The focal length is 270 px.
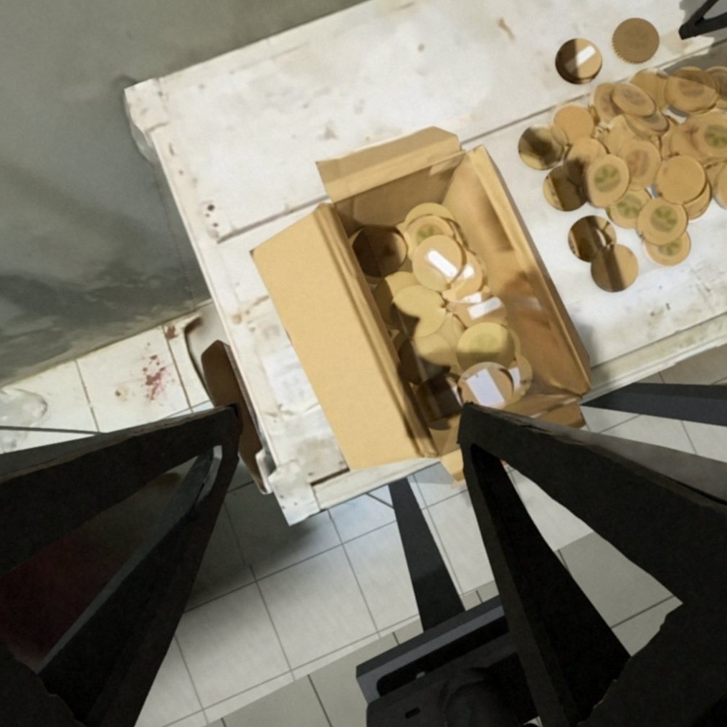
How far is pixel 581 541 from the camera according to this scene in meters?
0.88

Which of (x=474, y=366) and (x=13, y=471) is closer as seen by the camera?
(x=13, y=471)

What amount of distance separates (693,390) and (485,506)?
77.9 cm

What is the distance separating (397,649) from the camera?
0.29 metres

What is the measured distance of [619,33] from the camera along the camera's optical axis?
1.032ft

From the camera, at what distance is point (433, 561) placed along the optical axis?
0.41 meters

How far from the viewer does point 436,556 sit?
1.377 ft

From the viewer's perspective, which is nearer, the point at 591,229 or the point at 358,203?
the point at 358,203

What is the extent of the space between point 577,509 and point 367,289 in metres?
0.21

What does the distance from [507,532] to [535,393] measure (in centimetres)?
25.6

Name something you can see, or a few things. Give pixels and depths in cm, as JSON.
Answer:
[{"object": "glossy golden-tan disk", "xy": [444, 267], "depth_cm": 26.3}, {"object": "shiny golden-brown disk", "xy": [606, 262], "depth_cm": 30.3}, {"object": "brown disk", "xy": [643, 44], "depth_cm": 31.4}]

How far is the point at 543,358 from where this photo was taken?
0.820 ft

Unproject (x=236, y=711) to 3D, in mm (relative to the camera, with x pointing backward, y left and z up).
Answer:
(-851, 402, -1096)

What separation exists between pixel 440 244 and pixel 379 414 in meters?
0.18

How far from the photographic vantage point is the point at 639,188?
0.31 m

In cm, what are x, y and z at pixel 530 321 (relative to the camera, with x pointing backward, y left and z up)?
(-24.4, -15.3, 4.0)

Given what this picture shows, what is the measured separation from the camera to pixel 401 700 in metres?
0.25

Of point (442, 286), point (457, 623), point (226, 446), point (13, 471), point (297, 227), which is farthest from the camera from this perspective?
point (457, 623)
